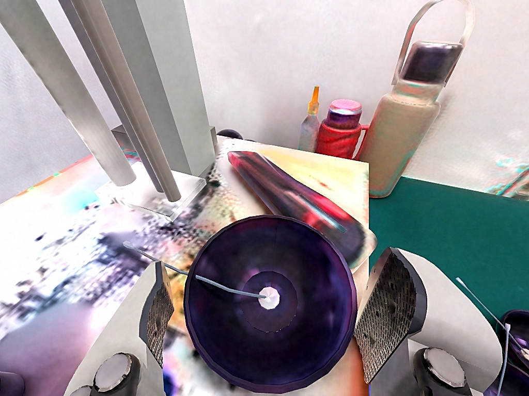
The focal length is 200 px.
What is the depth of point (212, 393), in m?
0.091
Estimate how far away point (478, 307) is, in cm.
26.4
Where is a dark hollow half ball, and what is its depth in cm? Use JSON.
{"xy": [275, 264], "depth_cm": 12.7}
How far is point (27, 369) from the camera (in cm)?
9.7
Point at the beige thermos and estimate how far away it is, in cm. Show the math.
Location: (393, 146)
Edges: (368, 128), (413, 154)
Span in the image = sqrt((413 - 368)^2 + (154 - 128)^2) = 52 px
Physical span: about 8.6 cm
Distance = focal length * physical span / span in the image = 200 * 8.6 / 52 = 33.1 cm
